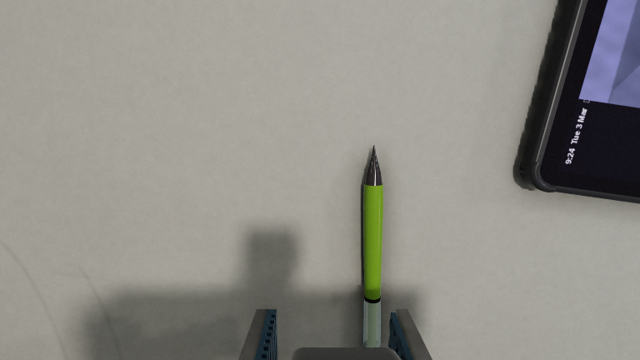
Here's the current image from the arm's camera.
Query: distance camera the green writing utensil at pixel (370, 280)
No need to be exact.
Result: 7 inches
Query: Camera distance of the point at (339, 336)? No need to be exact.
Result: 8 inches
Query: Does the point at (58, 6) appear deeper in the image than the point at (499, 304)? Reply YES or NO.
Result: NO
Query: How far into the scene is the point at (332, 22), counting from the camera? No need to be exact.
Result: 6 inches
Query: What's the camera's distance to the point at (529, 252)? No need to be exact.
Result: 7 inches
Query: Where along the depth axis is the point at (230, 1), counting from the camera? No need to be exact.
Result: 6 inches
